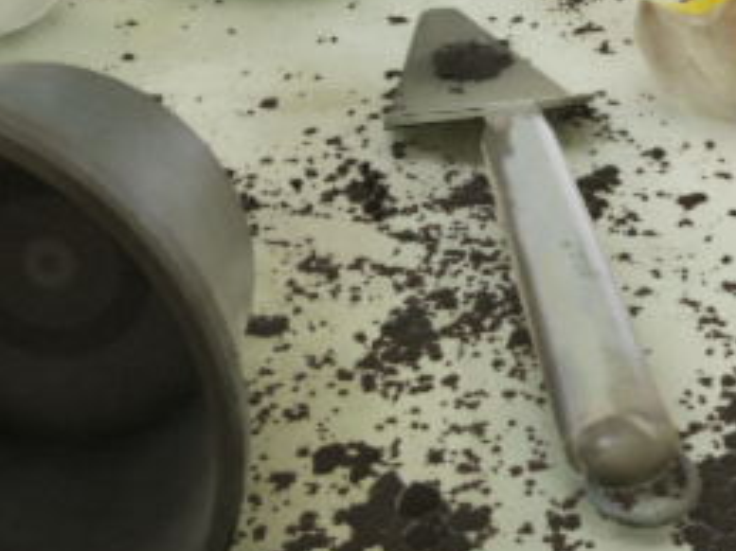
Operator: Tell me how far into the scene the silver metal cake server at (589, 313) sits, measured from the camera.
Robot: 0.261 metres
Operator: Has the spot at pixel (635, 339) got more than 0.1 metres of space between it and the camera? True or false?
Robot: true
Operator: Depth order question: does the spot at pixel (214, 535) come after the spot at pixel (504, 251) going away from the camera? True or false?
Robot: false
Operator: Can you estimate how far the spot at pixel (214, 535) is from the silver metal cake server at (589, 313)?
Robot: 0.100 metres
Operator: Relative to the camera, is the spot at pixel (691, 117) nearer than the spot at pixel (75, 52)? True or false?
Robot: true
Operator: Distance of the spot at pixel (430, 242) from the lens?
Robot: 0.323 metres
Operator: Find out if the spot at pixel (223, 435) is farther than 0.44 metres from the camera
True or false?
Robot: false
